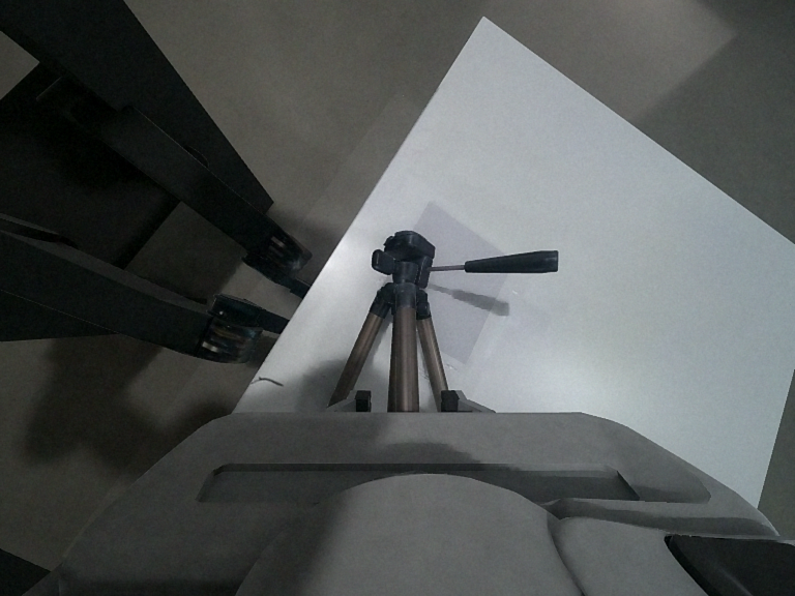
**Which way should you move, and how far in each direction, so you point directly at the tripod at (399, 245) in centimeters? Digits only. Count left and down as positive.**
0.4, -12.9

**would 20 centimetres of forward travel leave the gripper short of the point at (390, 260)
Write 1 for yes and 0 for no.**
0

**Determine how far the end effector tips are from the point at (552, 334). (in centimeters) Digits only.**
28.8

**Looking down the gripper's axis, how far ahead of the tips is the tripod in centimeters? Digits only.**
9.8

**In the left-right direction, how far is the point at (390, 260) from the fingers in centimeters? Digits only. Use signs: + is left.**
1.3

**How much should the claw move across and up or down to aim at the point at (428, 106) in centimeters? Digits only. Count left and down as positive.**
-3.9, -35.2

